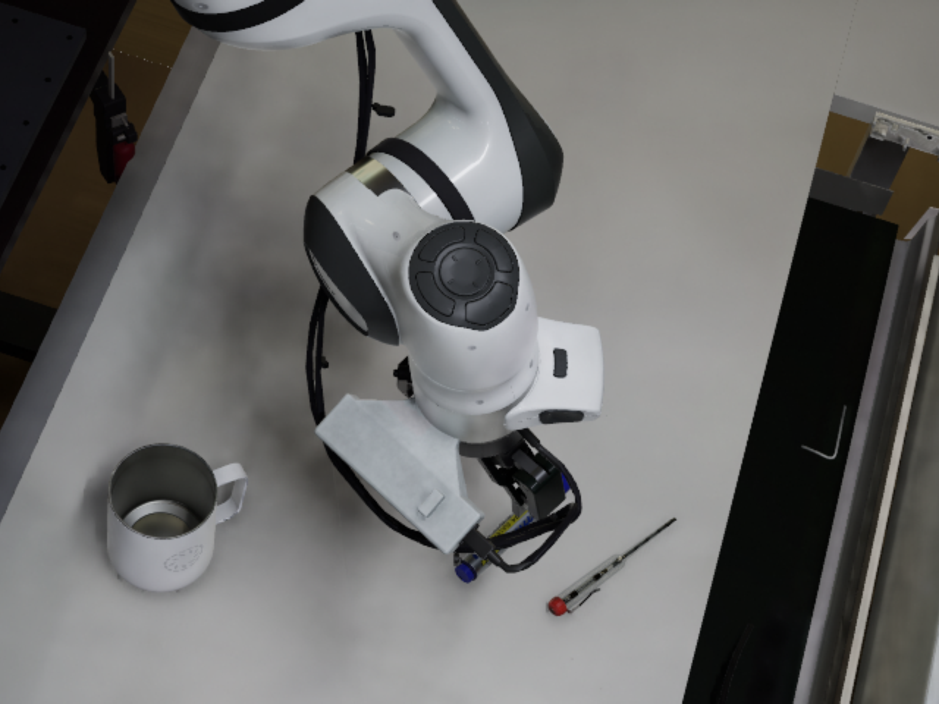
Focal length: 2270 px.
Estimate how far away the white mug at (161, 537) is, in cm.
184.3
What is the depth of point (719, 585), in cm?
199.7
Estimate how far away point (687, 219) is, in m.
2.051
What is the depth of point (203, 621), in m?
1.783
